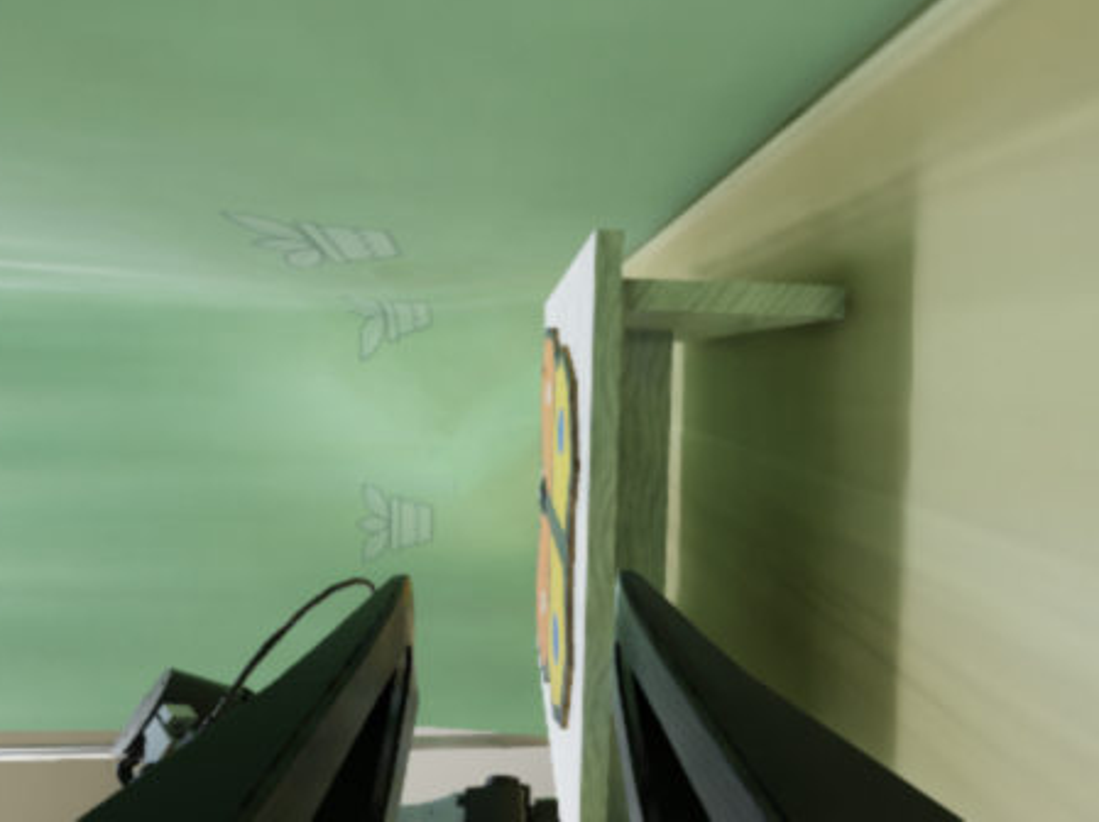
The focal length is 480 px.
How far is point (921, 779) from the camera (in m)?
0.15
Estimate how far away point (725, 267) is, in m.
0.28
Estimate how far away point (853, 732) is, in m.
0.18
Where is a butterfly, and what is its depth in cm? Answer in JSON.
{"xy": [571, 456], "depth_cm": 18.7}
